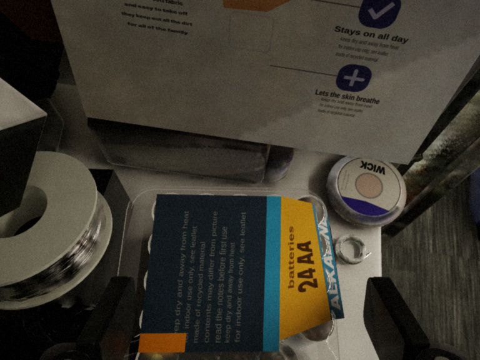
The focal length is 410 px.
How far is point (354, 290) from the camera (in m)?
0.207
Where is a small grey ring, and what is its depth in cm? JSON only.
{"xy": [360, 257], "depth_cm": 21.1}
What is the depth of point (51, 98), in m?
0.251
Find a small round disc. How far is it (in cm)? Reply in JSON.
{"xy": [350, 189], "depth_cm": 21.9}
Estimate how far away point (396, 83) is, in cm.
15.1
